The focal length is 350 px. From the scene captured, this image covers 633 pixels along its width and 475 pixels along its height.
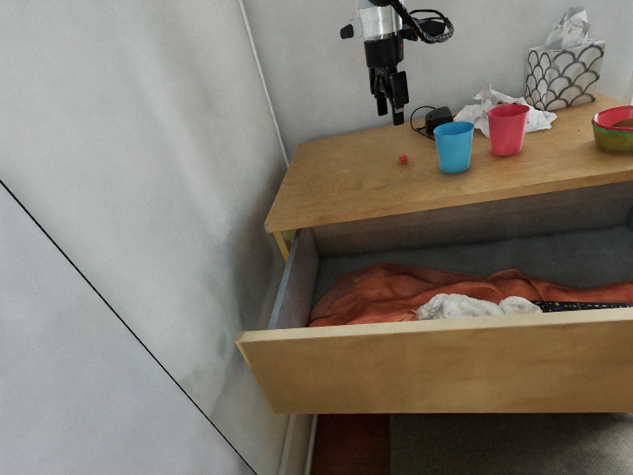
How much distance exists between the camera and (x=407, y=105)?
1062 millimetres

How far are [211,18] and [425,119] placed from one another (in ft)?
1.863

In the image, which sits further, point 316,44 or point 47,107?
point 316,44

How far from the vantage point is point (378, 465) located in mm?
987

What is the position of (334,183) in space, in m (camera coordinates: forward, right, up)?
(0.811, 0.041, 0.125)

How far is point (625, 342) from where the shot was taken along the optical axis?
437 millimetres

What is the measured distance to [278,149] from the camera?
1147 millimetres

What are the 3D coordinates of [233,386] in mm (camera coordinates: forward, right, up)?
(710, -168, -302)

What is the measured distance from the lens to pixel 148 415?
15.89 inches

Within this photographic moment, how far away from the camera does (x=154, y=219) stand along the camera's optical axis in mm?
535

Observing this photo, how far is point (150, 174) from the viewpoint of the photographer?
537mm

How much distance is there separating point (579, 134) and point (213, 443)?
0.887 m

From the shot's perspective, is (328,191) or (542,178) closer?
(542,178)

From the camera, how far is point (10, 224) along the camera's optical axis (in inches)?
12.04

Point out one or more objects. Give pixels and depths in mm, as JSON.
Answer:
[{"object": "patterned tissue box", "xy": [555, 87], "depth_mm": 825}, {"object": "blue cup", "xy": [453, 147], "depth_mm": 678}, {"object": "red cup", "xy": [503, 131], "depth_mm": 694}, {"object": "red bowl", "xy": [611, 119], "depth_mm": 681}]

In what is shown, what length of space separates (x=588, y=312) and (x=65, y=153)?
2.152 ft

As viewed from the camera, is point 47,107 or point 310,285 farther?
point 310,285

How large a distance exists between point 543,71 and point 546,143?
0.235 meters
